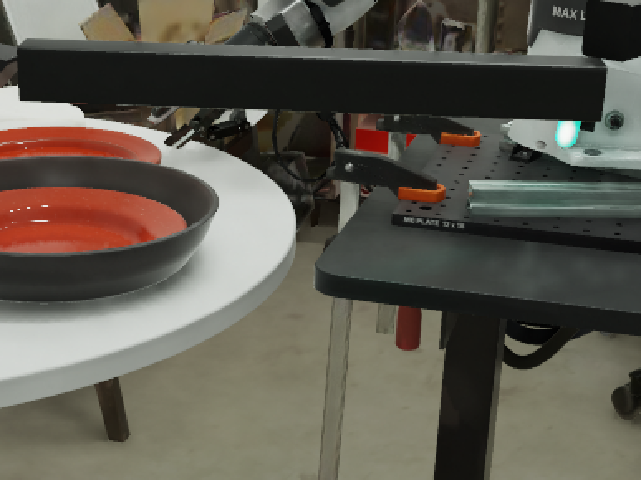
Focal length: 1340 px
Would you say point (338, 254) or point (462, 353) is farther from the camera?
point (462, 353)
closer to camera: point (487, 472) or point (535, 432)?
point (487, 472)
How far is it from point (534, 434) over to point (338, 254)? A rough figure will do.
5 ft
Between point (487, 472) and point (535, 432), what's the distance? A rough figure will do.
4 ft
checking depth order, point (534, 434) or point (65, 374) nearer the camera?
point (65, 374)
